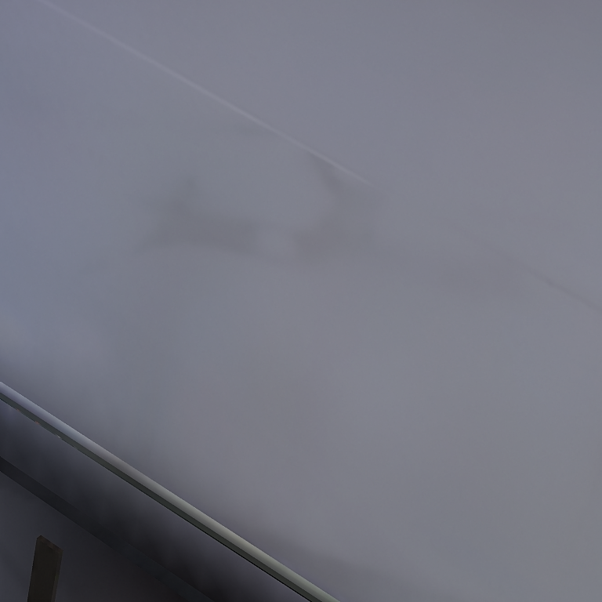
Q: What's the z-distance of the spot at pixel (52, 596) from the camera in feet? Reply in plain English.
A: It's roughly 4.4 ft from the lens.
Q: At what distance from the camera does the spot at pixel (41, 571) appear in feet? Reply in plain English.
A: Close to 4.4 ft.
Q: Please tell me the depth of the spot at pixel (46, 566) as seen from the camera. Measure in feet. Reply in plain English.
A: Approximately 4.3 ft.
Q: What distance separates the spot at pixel (56, 545) from the camera in feet? Reply in plain English.
A: 4.3 ft, roughly.
Q: Camera distance of the spot at pixel (53, 598) in feet? Reply in plain English.
A: Close to 4.4 ft.
